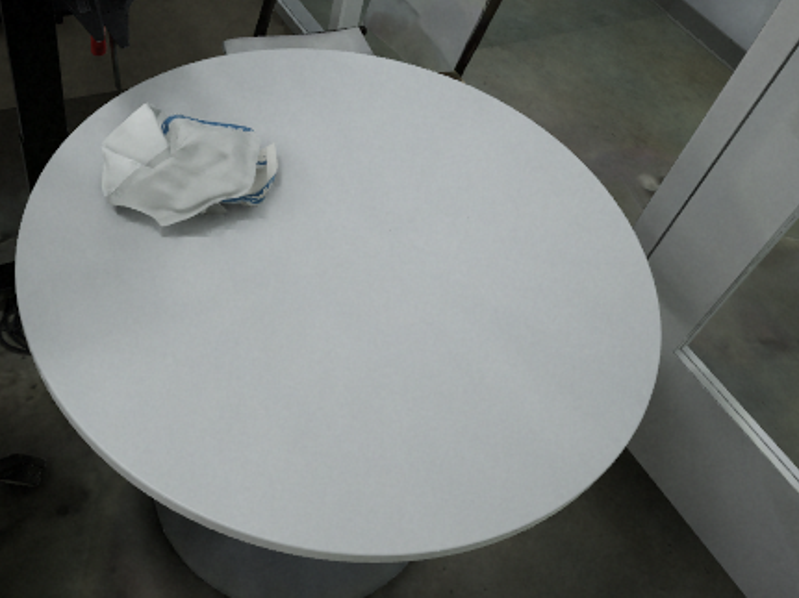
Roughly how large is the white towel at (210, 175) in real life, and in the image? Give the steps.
Actual size ≈ 22.3 cm
Opposite edges: (104, 154), (270, 188)
Size in pixels = √((270 - 104)² + (188 - 154)²) = 169 px
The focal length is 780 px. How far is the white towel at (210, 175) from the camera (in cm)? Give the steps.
Distance from the camera = focal length · actual size / size in pixels = 780 · 22.3 / 169 = 102.9 cm
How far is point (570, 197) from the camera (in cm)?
129.7
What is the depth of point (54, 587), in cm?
136.4
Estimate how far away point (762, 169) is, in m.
1.376
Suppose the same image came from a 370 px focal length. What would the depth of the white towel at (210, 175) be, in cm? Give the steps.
Distance from the camera = focal length · actual size / size in pixels = 370 · 22.3 / 169 = 48.8 cm
